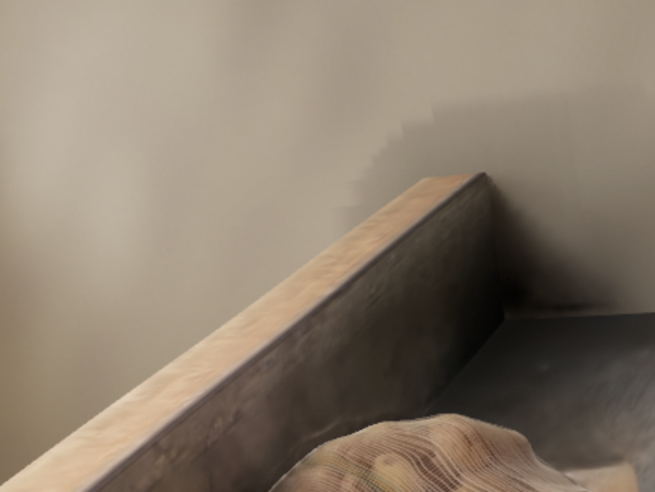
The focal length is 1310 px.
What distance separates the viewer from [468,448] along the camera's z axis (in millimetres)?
1629

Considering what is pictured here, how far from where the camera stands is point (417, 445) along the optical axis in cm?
162.8

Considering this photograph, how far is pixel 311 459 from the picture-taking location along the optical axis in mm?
1625

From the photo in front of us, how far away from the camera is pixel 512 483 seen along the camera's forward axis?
158.5 centimetres

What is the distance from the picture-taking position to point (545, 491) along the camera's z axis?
157.5 cm
